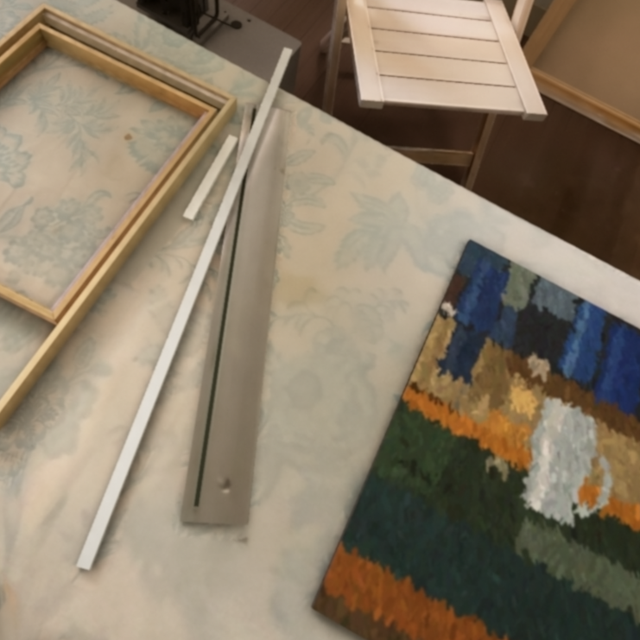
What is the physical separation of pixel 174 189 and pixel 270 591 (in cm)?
37.3

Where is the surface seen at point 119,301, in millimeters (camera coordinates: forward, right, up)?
(456, -186, 18)

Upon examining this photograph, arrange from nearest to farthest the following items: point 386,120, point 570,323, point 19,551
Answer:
point 19,551
point 570,323
point 386,120

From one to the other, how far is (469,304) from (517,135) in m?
1.392

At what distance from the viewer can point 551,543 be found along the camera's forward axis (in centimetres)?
44.3

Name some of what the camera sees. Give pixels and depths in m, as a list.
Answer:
- grey metal ruler (237, 415): 0.437 m
- white slatted chair (427, 33): 1.103 m
- white strip (214, 169): 0.511 m

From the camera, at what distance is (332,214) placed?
52.2 cm

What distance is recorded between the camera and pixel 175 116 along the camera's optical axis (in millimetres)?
531

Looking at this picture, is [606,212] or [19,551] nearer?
[19,551]

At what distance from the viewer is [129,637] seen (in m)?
0.382

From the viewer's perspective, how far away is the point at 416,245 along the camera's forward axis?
1.728 ft

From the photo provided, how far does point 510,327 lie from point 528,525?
0.181m

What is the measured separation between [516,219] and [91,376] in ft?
1.552

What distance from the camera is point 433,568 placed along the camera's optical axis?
42.1cm

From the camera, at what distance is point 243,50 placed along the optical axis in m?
1.138

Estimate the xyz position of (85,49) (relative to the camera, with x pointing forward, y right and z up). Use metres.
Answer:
(0.514, -0.257, 0.297)

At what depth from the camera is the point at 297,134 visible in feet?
1.801

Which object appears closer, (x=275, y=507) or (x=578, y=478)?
(x=275, y=507)
